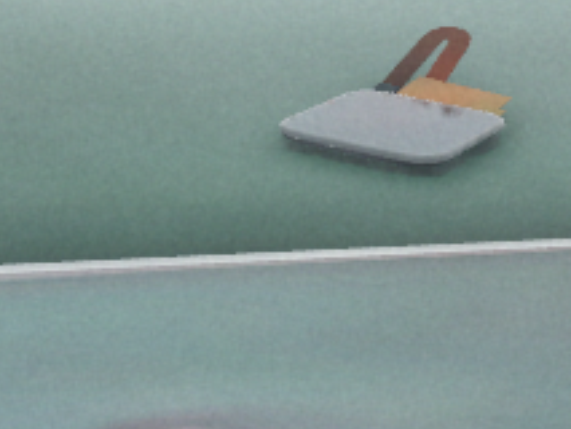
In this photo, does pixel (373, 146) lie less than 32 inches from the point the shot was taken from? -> Yes
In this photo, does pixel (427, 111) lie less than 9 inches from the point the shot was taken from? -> No
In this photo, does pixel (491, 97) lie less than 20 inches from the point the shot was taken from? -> Yes
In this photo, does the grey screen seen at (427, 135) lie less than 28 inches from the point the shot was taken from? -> Yes
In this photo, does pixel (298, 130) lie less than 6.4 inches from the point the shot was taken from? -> No
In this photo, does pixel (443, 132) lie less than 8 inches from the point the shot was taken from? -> No
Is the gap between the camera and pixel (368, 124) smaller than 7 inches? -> No
